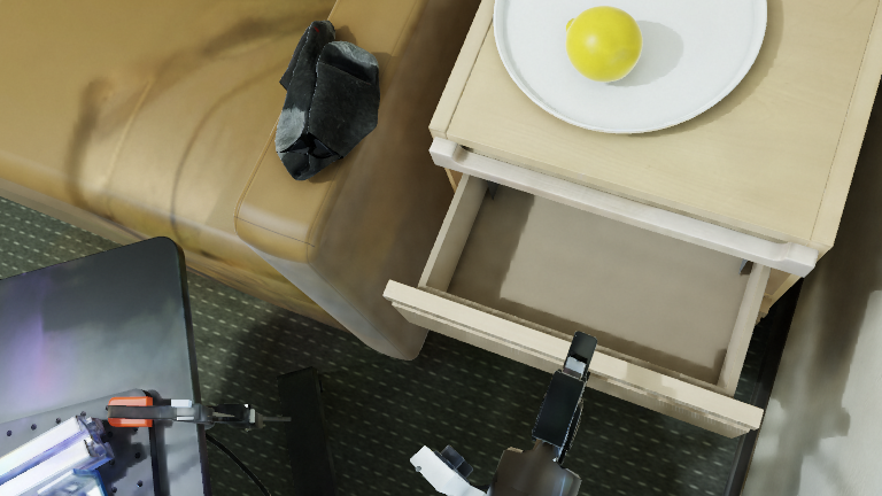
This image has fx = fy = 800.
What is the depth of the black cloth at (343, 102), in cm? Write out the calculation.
Real size ≈ 9.8 cm
Edge pixels: (286, 98), (378, 105)
Size in the image = √((378 − 286)² + (105 − 98)²) = 92 px
Distance from the camera = focal length × real size / size in the image = 800 × 9.8 / 92 = 85.2 cm
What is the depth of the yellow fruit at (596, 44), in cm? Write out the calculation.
Real size ≈ 7.2 cm
Edge pixels: (565, 44), (642, 44)
Size in the image = 642 − 565 = 77 px
Distance from the camera = focal length × real size / size in the image = 800 × 7.2 / 77 = 74.8 cm
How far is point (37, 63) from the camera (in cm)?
125.9
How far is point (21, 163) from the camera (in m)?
1.217
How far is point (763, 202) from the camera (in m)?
0.730
